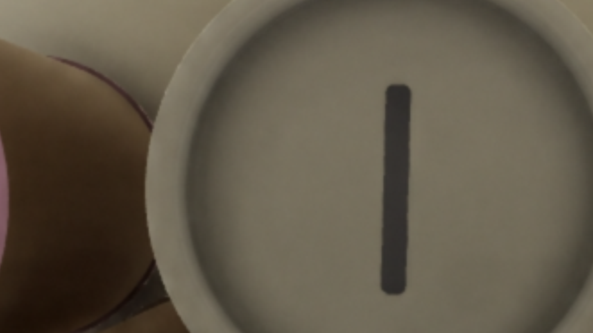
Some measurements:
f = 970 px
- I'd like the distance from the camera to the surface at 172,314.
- 0.205m.
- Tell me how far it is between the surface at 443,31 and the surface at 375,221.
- 0.031m.
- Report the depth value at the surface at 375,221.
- 0.146m.
